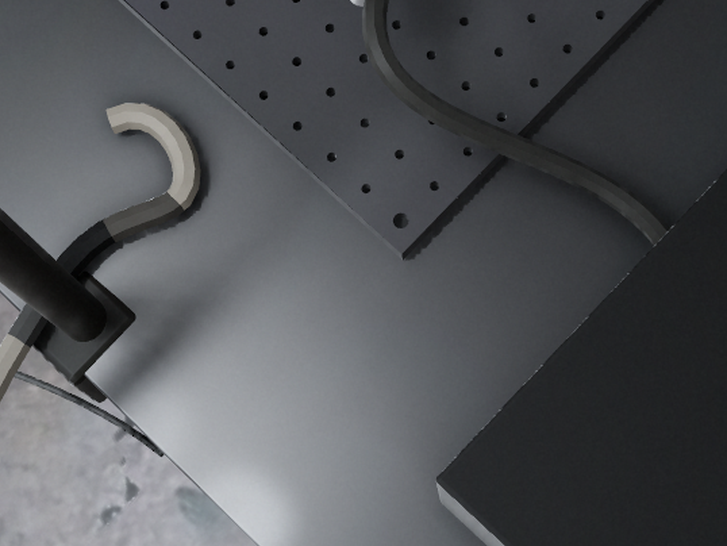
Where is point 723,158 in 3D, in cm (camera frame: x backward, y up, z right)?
(-84.6, 5.9, 18.8)

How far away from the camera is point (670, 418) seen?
2.368 feet

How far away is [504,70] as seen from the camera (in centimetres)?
85.3

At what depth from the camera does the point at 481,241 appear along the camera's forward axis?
844 millimetres

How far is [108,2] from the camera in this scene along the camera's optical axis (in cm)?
89.3

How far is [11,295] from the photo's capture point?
85.6 cm

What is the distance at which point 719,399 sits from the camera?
722mm

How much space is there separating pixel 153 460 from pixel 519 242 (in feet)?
3.728

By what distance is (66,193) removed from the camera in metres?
0.867

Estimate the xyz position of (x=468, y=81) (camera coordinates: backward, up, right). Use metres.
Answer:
(-0.853, 0.100, 0.055)

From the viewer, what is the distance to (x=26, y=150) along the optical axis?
34.45 inches

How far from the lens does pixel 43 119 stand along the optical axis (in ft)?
2.883

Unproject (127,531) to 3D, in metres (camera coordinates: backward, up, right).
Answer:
(-1.883, -0.308, -0.281)
